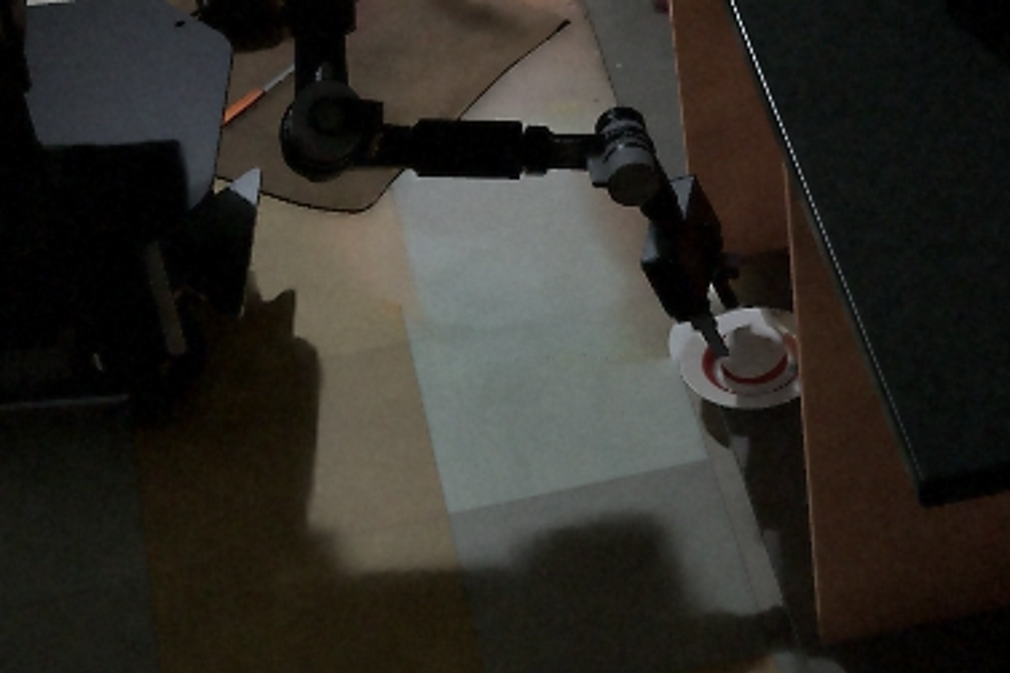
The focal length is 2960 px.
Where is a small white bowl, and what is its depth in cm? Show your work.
Pixel: (767, 368)
Edge pixels: (754, 325), (754, 390)
Apparent span = 390 - 325 = 65 px
True span ≈ 7.6 cm
Distance = focal length * true span / apparent span = 2960 * 7.6 / 65 = 346.1 cm
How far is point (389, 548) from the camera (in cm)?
336.6
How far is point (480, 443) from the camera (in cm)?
346.1
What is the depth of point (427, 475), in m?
3.44
